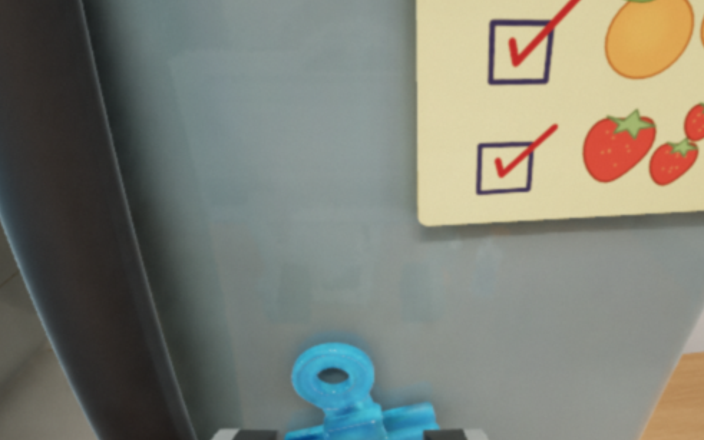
[INFO] distance from camera to the blue clip magnet near [367, 434]: 5.1 inches.
[INFO] point [327, 111] distance from lens: 3.7 inches.
[INFO] farther target (point [136, 215], point [481, 46]): Point [136, 215].
[INFO] point [581, 283] camera range: 4.5 inches.
[INFO] point [630, 89] range from camera: 3.4 inches.
[INFO] viewer distance to point [9, 235]: 3.2 inches.
[INFO] point [415, 26] camera depth: 3.3 inches.
